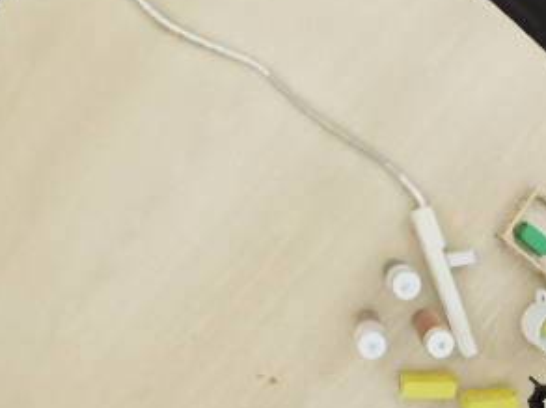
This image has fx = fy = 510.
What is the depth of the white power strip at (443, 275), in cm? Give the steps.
Physical size ~ 26.4 cm
Edges: (420, 208), (472, 355)
Size in the image = sqrt((472 - 420)**2 + (355 - 208)**2) = 156 px
Depth = focal length * physical size / size in the image = 510 * 26.4 / 156 = 86.3 cm
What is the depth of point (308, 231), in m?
0.861
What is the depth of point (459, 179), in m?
0.838
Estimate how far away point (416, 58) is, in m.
0.814
